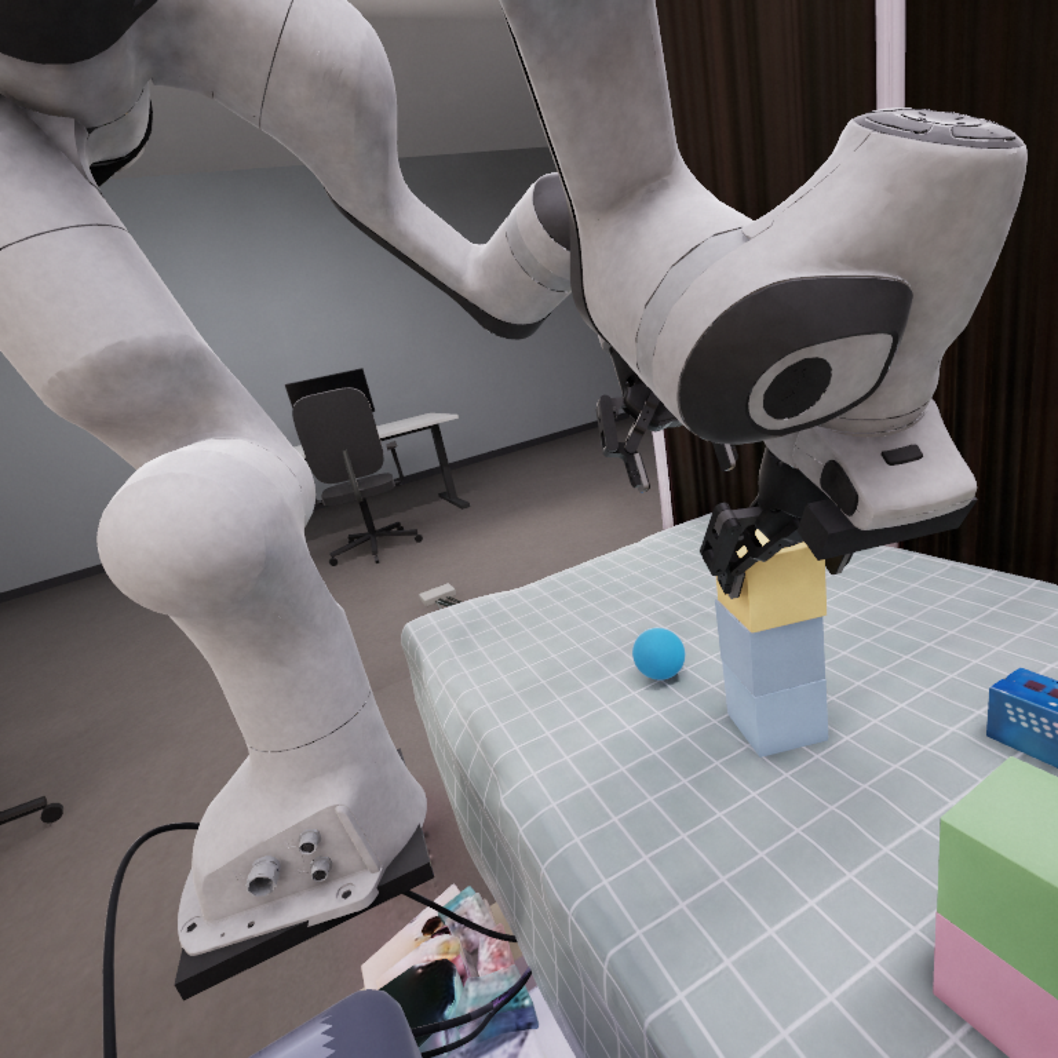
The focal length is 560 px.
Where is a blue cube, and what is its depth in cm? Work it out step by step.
Position in the image: (781, 725)
Endpoints: (727, 710), (826, 705)
Size in pixels = √((826 − 727)² + (710 − 705)²) = 99 px
Actual size ≈ 9.9 cm
Distance from the camera = focal length × actual size / size in pixels = 560 × 9.9 / 99 = 56.0 cm
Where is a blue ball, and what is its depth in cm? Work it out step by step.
Position in the image: (653, 659)
Endpoints: (640, 635), (677, 672)
Size in pixels = √((677 − 640)² + (672 − 635)²) = 52 px
Actual size ≈ 6.0 cm
Distance from the camera = focal length × actual size / size in pixels = 560 × 6.0 / 52 = 64.6 cm
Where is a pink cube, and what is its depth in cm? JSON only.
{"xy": [1004, 1020], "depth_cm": 30.2}
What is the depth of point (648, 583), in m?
0.94
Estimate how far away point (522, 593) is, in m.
1.01
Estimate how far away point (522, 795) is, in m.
0.56
